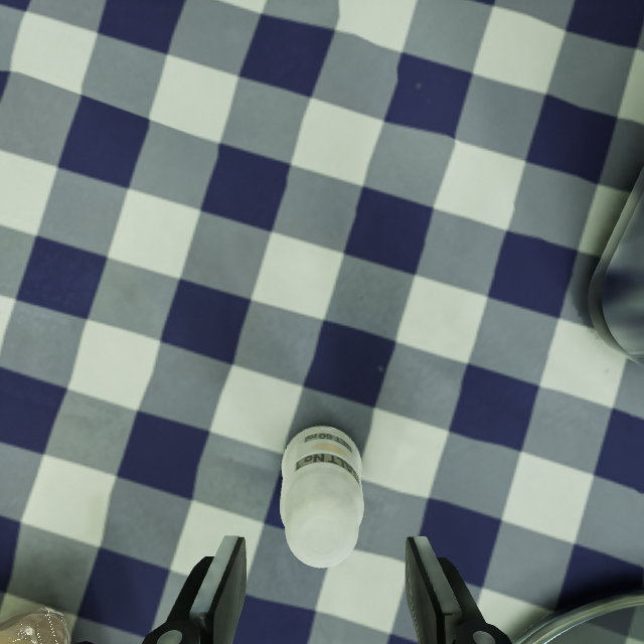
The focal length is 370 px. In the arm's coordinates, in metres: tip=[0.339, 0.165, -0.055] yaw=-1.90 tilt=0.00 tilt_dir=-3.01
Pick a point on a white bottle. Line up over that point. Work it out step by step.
White bottle: at (324, 495)
Spot straight below the gripper: (324, 539)
Error right in the image ≈ 0.000 m
Error up in the image ≈ 0.015 m
Image right, in the arm's axes = (cos(yaw), sin(yaw)) = (cos(-1.90), sin(-1.90)) = (-0.323, -0.946)
Image up, in the arm's axes = (-sin(yaw), cos(yaw)) = (0.946, -0.323)
Move = error right * image right + error up * image up = 0.000 * (-0.323, -0.946) + 0.015 * (0.946, -0.323) = (0.014, -0.005) m
Goal = tip + move = (0.339, 0.165) + (0.014, -0.005) = (0.353, 0.160) m
Distance to move = sqrt(0.014^2 + (-0.005)^2) = 0.015 m
Already lined up (within 0.02 m)? 0.015 < 0.02, so yes
